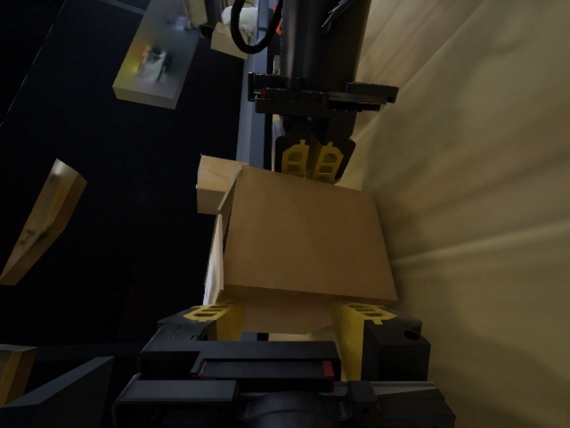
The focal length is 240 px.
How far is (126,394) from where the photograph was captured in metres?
0.07

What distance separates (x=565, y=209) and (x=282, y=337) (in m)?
0.38

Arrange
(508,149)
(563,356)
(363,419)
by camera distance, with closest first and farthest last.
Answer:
(363,419) < (563,356) < (508,149)

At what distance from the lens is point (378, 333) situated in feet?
0.32

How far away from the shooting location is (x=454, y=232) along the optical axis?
14.0 cm

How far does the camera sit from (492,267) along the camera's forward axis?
12.0 cm

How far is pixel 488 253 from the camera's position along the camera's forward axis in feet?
0.40

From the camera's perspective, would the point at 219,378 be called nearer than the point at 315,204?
Yes

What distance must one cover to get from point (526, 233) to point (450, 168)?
5.4 cm

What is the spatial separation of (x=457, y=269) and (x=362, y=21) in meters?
0.16

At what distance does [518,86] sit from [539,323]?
4.39 inches

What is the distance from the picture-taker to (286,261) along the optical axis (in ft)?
0.51

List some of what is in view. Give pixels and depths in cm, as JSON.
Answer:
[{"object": "brown box", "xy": [297, 234], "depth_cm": 16.7}]

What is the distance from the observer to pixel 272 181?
186mm

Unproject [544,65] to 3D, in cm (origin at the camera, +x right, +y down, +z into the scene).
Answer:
(11.9, -6.8, 10.9)

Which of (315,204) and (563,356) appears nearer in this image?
(563,356)

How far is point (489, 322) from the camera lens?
11.8 cm

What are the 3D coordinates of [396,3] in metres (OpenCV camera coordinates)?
(0.100, -0.189, 0.213)
